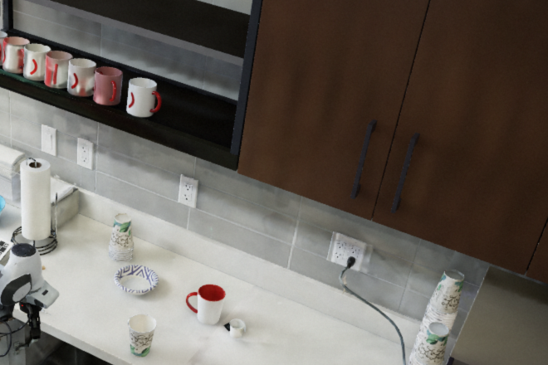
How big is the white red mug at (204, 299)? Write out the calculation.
Physical size ≈ 12.4 cm
Edges: (199, 321), (209, 284)
Size in pixels = √((209 - 199)² + (321 - 284)²) = 38 px
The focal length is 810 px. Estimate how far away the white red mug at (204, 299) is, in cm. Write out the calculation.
Distance = focal length · physical size / size in pixels = 810 · 12.4 / 38 = 264.3 cm
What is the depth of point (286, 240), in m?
2.73
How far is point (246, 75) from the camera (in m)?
2.14
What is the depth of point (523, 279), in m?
2.31
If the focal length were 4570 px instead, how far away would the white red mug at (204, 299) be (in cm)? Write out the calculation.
Distance = focal length · physical size / size in pixels = 4570 · 12.4 / 38 = 1491.3 cm
